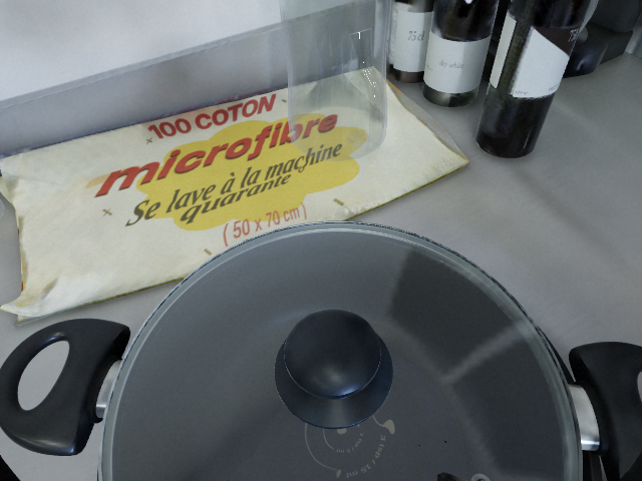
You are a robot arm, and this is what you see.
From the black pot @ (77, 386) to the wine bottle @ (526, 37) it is 48.6 centimetres.
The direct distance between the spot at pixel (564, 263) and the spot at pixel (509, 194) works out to 10.4 centimetres.
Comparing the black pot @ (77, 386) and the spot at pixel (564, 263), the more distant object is the spot at pixel (564, 263).
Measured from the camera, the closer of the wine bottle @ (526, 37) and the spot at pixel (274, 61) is the wine bottle @ (526, 37).
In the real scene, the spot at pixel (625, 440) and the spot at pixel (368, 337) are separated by 14.2 centimetres, point to point.
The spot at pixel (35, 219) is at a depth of 49.8 centimetres.
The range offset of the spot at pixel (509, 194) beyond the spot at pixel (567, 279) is 8.1 centimetres.
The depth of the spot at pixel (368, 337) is 20.7 centimetres.
